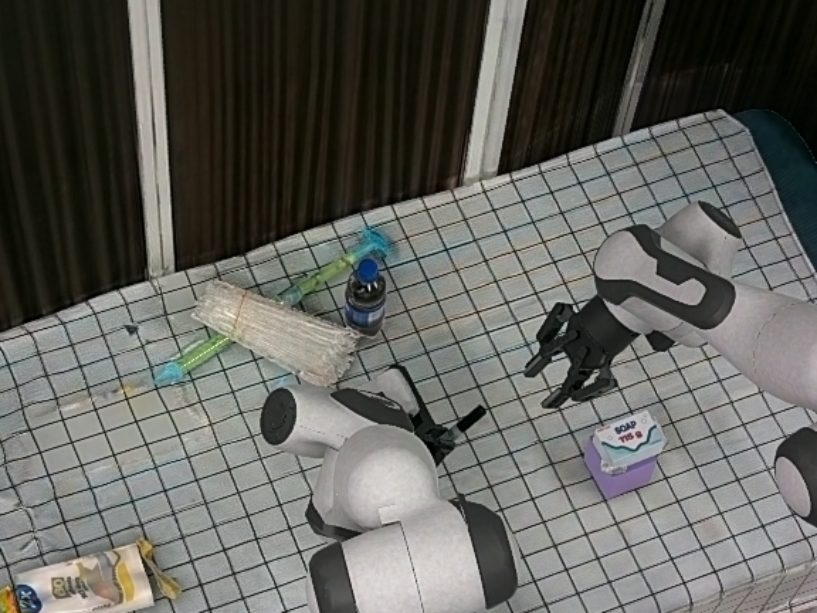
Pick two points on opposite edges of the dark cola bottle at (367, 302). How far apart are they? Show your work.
Real size: about 5.6 cm
Opposite edges: (344, 301), (385, 304)
Apparent size = sqrt((385 - 344)^2 + (304 - 301)^2) = 41 px
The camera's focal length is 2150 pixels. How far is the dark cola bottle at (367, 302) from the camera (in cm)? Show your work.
Depth = focal length * real size / apparent size = 2150 * 5.6 / 41 = 293.7 cm
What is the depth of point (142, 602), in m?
2.80
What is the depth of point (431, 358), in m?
3.04
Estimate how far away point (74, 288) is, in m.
3.07
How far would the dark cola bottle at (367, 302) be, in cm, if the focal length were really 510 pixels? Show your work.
Depth = focal length * real size / apparent size = 510 * 5.6 / 41 = 69.7 cm
